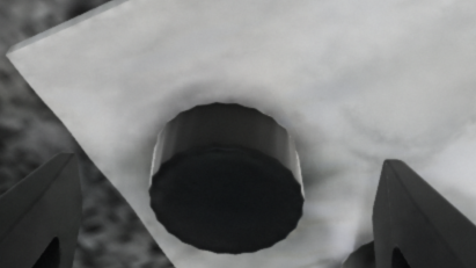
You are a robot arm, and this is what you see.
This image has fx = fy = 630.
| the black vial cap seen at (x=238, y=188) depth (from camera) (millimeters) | 106 |
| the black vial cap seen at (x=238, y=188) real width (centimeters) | 2.5 |
